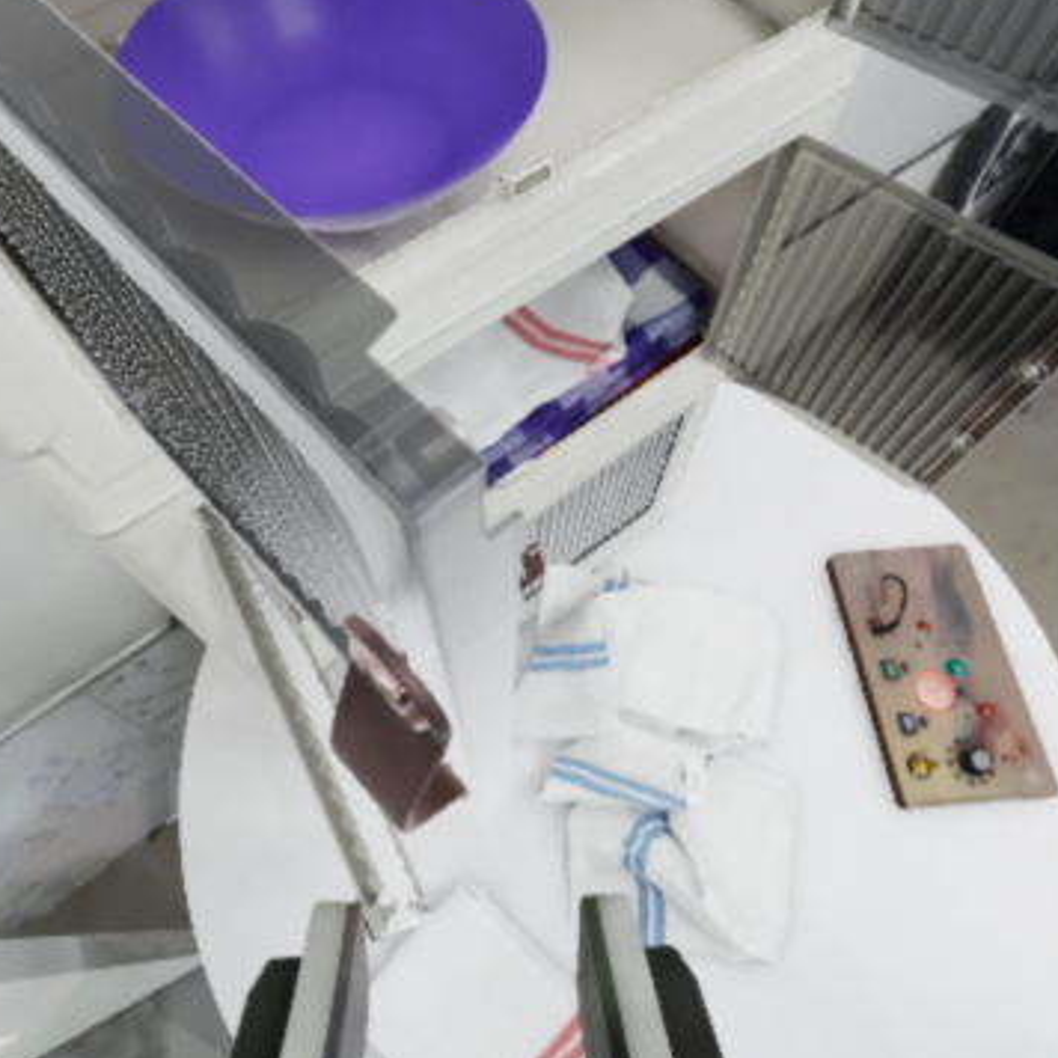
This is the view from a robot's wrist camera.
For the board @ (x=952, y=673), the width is 15.7 centimeters.
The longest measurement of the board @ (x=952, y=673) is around 26.4 centimeters.
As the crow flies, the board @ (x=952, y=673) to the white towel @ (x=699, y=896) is 37.2 centimeters.
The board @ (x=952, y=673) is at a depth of 79.8 centimeters.
